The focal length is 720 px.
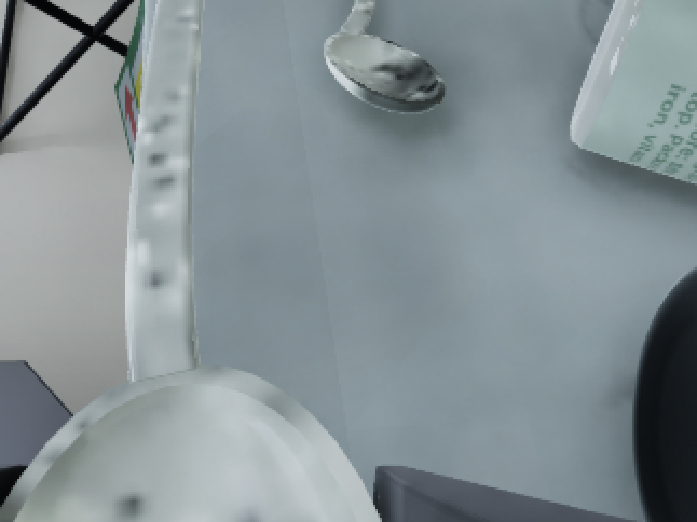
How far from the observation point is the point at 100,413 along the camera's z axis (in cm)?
6.1

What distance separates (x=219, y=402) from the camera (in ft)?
0.21

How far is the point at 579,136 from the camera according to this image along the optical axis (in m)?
0.19

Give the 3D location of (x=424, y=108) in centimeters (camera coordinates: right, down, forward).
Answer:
(2.0, -4.1, 19.6)

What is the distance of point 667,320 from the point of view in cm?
14.6

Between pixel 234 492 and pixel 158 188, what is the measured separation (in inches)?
1.18

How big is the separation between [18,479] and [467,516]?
0.127 feet

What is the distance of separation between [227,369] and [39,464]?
1.7 centimetres

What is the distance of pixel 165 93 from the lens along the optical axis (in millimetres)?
80

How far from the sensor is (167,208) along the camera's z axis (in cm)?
7.0

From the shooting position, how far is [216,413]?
0.207 ft

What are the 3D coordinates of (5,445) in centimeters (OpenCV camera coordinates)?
(-31.7, 17.0, 65.7)

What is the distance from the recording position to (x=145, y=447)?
6.2cm

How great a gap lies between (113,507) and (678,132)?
0.16 metres

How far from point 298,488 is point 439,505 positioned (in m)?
0.02

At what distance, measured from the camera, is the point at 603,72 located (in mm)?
175

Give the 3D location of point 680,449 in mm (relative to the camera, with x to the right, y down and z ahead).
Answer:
(62, 35, 143)
